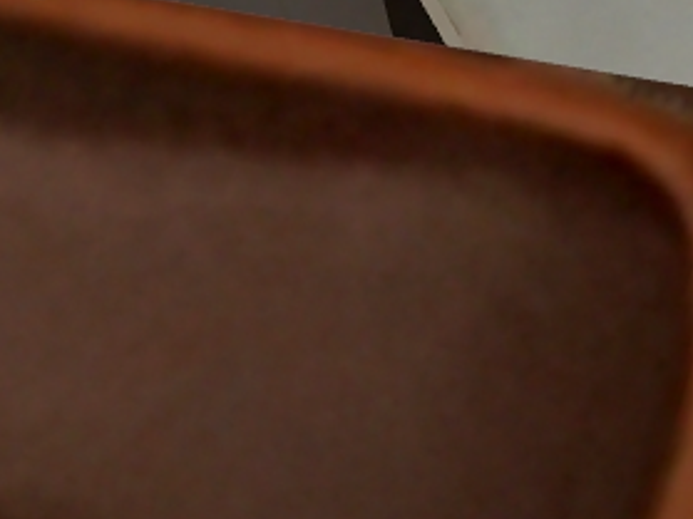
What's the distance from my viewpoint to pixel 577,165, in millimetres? ~232 mm
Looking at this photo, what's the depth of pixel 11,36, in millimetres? ~246 mm
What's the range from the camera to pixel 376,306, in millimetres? ~229 mm
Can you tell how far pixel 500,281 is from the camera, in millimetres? ~229 mm
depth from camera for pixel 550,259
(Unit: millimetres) ~229 mm
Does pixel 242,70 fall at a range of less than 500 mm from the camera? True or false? True
